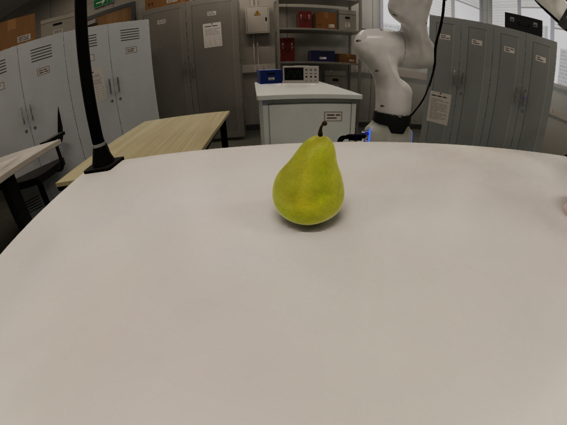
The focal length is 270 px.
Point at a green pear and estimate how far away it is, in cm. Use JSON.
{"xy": [307, 181], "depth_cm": 24.8}
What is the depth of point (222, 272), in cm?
22.5
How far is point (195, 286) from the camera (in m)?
0.210
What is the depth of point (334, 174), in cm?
26.1
